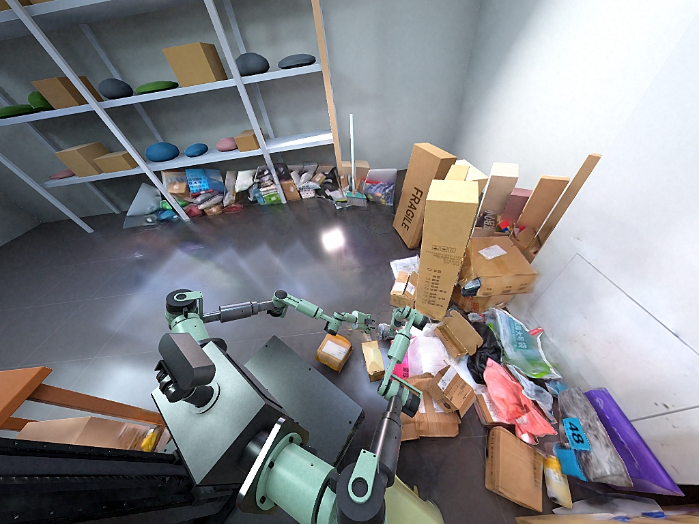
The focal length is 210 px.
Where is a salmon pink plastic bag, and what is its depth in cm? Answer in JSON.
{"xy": [499, 392], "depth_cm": 91.5}
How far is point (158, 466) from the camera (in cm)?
52.4
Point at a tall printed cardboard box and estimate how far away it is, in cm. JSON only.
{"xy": [458, 214], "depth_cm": 82.6}
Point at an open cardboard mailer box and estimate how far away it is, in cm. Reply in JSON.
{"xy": [459, 342], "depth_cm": 117.7}
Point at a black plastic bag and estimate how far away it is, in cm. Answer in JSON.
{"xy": [492, 353], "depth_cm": 101.9}
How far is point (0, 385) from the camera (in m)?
0.61
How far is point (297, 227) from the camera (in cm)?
237.2
